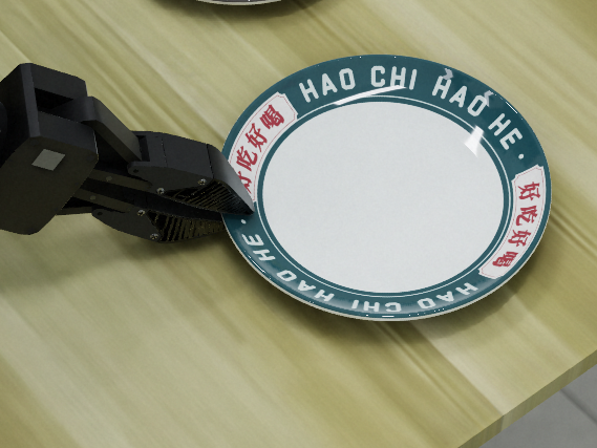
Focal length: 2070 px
From where the picture was taken, the white plate at (x=443, y=198) is about 1.25 meters away.
Looking through the camera, the spot at (x=456, y=278) is about 1.21 meters away.
The spot at (x=260, y=313) lies at roughly 1.21 meters from the camera.
Judging by eye, the spot at (x=163, y=406) is 1.17 meters from the camera.
Seen from the camera, the spot at (x=348, y=419) lies at a depth of 1.16 meters.
The direct distance between the spot at (x=348, y=419) and the white plate at (x=443, y=198) works out to 0.16 meters.
Measured point to point, the spot at (x=456, y=278) and the spot at (x=163, y=406) are 0.19 meters apart.
The distance from the camera to the spot at (x=167, y=348) is 1.19 meters.
